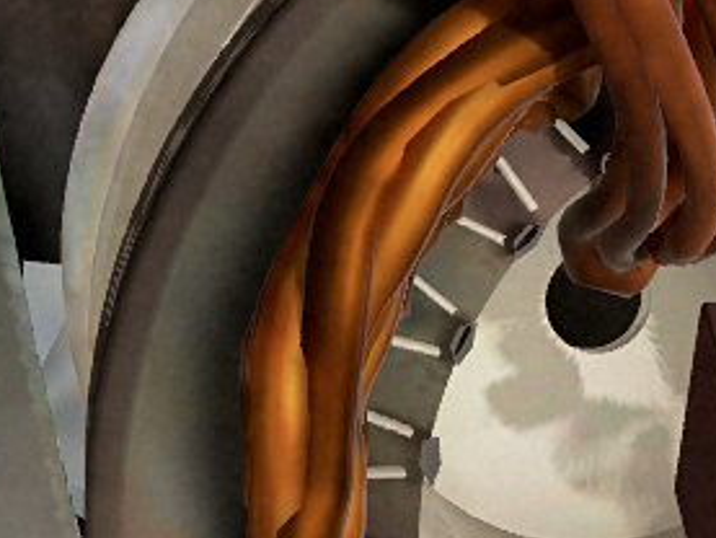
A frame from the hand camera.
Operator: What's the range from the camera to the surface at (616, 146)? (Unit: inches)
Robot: That's 6.5 in.
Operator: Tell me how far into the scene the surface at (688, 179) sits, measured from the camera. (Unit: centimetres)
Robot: I'd say 17.1 cm.
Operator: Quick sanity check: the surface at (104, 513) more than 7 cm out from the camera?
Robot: yes
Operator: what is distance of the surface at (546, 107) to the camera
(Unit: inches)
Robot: Maybe 6.7 in.
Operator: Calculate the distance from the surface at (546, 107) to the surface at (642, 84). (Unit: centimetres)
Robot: Just about 1.6 cm.
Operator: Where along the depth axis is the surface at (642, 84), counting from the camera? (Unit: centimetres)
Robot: Looks like 15.4 cm.
